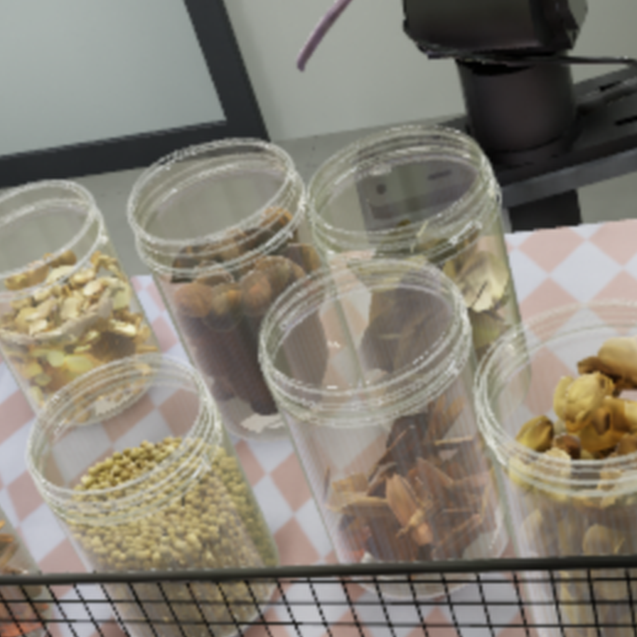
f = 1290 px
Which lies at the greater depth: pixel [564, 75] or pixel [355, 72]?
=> pixel [355, 72]
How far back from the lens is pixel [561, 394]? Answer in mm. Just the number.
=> 484
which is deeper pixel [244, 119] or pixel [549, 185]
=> pixel [244, 119]
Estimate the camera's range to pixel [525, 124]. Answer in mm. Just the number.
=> 747
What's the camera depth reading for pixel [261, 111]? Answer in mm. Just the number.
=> 2413
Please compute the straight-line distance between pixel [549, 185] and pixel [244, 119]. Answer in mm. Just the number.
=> 1677
